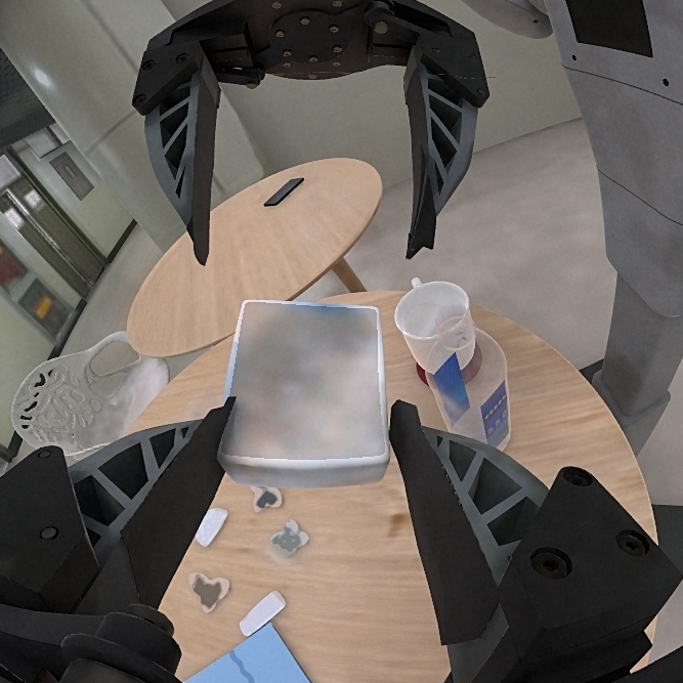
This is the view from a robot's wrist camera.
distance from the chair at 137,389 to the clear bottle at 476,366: 158.8 cm
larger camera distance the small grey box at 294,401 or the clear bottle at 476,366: the clear bottle
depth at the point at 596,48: 19.1 cm
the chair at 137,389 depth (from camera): 148.8 cm
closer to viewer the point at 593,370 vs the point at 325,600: the point at 325,600
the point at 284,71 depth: 15.6 cm
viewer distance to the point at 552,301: 142.6 cm
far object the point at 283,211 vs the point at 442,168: the point at 283,211
